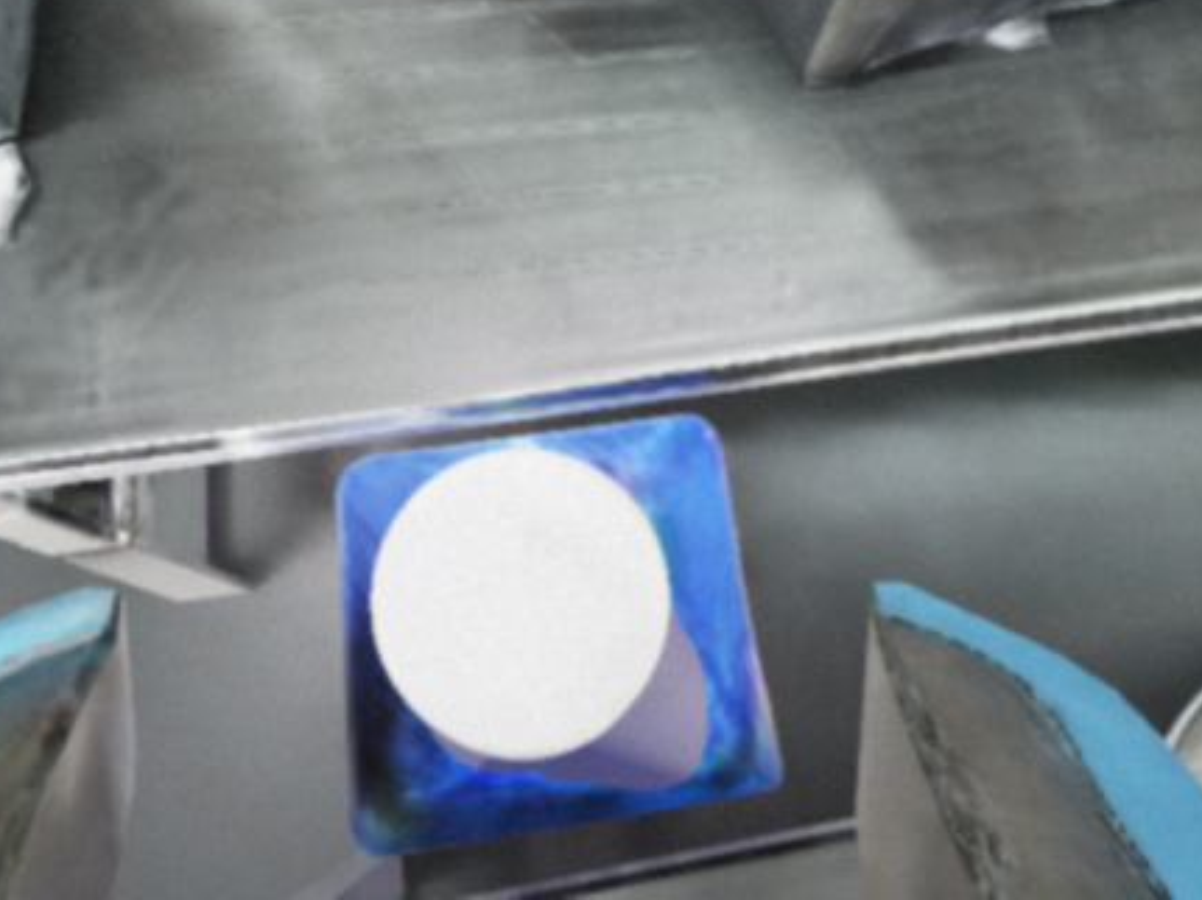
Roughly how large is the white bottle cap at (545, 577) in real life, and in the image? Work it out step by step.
Physical size ≈ 3.8 cm
Endpoints: (413, 709), (628, 495)
Size in pixels = √((628 - 413)² + (709 - 495)²) = 303 px
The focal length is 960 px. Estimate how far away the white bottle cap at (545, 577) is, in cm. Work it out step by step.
Depth = focal length · physical size / size in pixels = 960 · 3.8 / 303 = 12.0 cm
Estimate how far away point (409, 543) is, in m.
0.125
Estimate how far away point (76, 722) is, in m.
0.086
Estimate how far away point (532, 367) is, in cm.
17.1
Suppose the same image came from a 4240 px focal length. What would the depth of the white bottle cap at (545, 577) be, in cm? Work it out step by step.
Depth = focal length · physical size / size in pixels = 4240 · 3.8 / 303 = 53.2 cm
